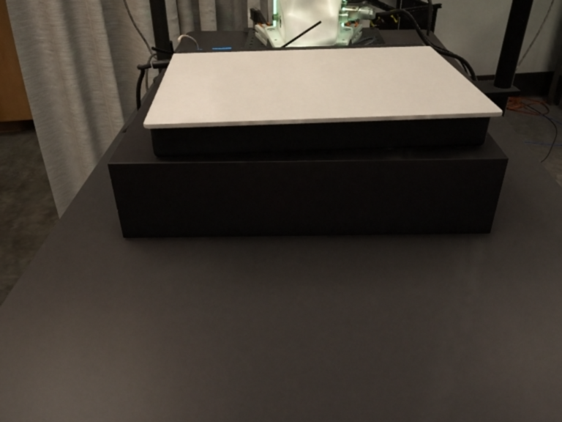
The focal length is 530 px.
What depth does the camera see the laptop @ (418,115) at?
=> about 49.6 cm
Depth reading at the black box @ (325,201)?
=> about 54.9 cm
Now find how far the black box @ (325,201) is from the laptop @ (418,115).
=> about 12.7 cm
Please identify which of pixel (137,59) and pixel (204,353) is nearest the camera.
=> pixel (204,353)
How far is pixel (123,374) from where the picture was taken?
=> about 41.9 cm
